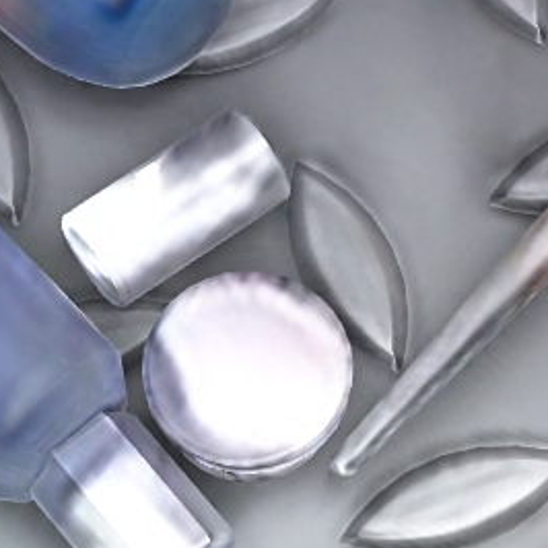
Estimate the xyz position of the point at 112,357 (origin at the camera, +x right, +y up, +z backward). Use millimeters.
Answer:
(-18, -9, -412)

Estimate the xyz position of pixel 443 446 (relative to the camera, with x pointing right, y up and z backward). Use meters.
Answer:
(0.020, -0.020, -0.427)

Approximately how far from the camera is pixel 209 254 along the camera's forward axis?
43.6 centimetres

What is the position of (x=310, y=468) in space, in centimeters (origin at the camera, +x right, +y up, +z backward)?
(0.4, -2.2, -42.6)

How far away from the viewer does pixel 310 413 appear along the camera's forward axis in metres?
0.416

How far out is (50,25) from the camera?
42.6 centimetres

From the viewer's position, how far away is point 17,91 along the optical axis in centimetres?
44.5

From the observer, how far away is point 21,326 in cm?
40.9

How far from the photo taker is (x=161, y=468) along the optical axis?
410 millimetres

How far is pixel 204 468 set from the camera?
0.425 meters

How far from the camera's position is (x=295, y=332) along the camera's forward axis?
420 mm

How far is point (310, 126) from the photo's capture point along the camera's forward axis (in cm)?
44.3
